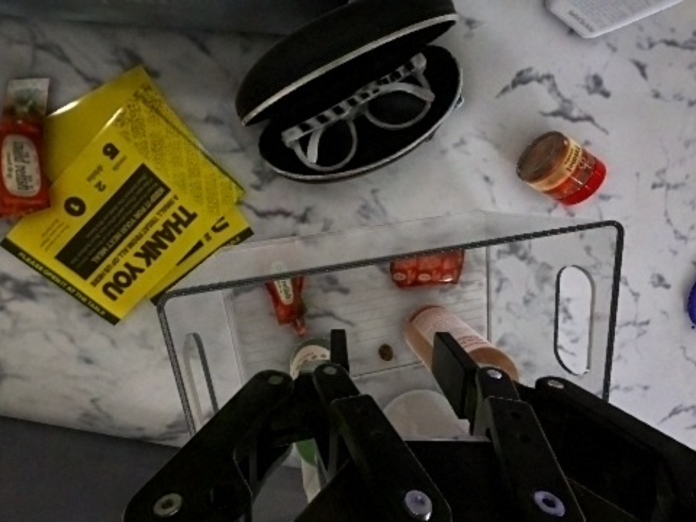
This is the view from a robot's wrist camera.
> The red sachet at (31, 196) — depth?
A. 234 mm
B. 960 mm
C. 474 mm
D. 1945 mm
A
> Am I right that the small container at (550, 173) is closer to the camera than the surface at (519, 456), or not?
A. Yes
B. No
B
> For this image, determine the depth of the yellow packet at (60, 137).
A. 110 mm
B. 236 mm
B
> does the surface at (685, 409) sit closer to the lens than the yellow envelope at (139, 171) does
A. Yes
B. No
B
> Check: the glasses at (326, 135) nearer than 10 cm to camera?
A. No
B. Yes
A
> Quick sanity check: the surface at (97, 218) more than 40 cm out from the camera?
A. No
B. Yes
A
